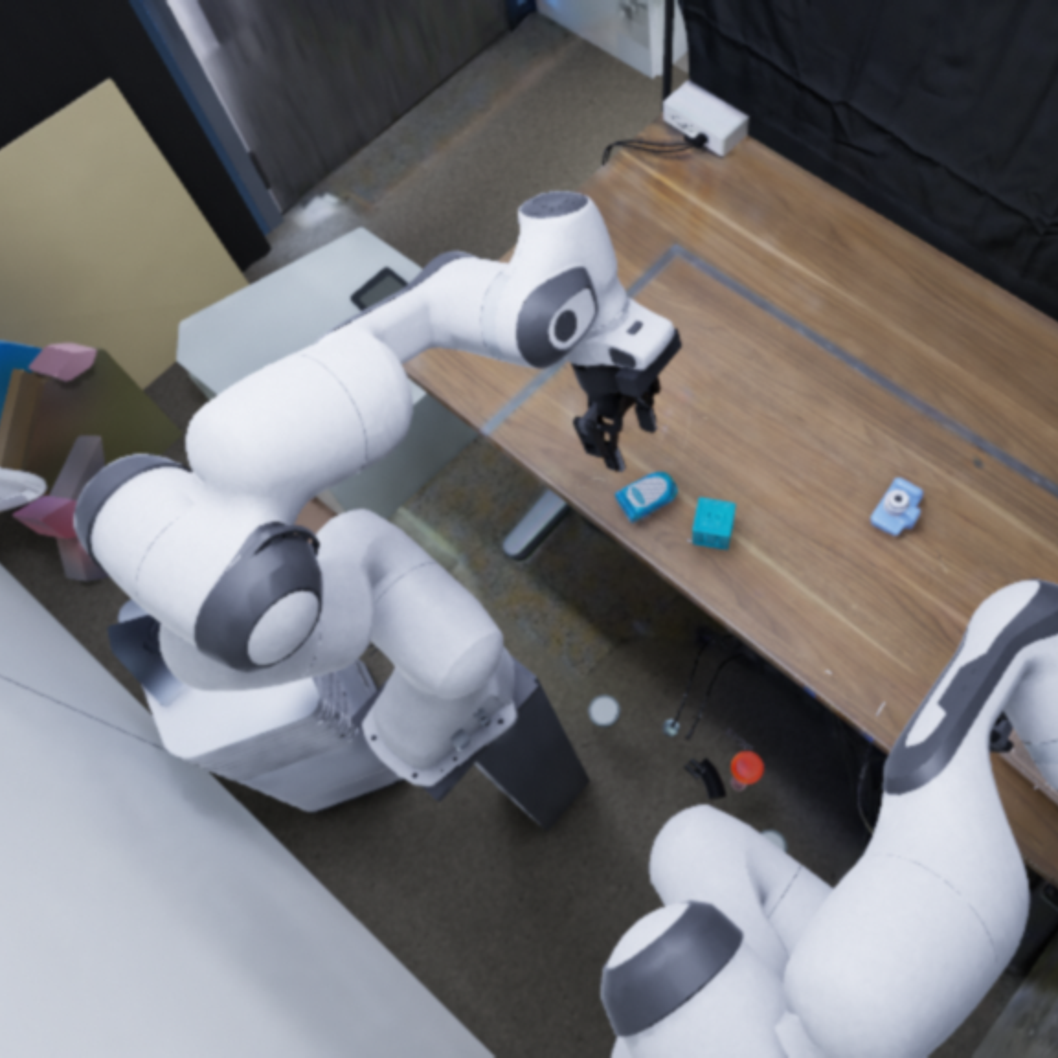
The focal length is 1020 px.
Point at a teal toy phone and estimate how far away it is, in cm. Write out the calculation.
Position in the image: (634, 502)
Edges: (622, 510), (673, 482)
Span in the image = √((673 - 622)² + (510 - 482)²) = 58 px
Real span ≈ 8.8 cm
Distance = focal length × real span / span in the image = 1020 × 8.8 / 58 = 154.8 cm
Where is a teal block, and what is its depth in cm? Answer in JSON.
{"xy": [719, 520], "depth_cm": 146.8}
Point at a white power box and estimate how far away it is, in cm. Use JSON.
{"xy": [730, 127], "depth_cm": 177.1}
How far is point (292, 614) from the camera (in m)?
0.773
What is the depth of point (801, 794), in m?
2.215
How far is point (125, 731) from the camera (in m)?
1.980
